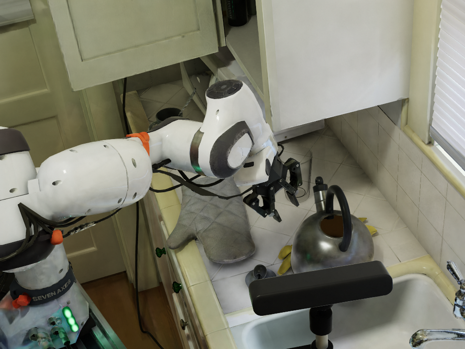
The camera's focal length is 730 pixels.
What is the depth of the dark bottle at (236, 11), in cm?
200.8
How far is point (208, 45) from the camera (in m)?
1.900
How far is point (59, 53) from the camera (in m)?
2.452
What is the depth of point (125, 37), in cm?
180.9
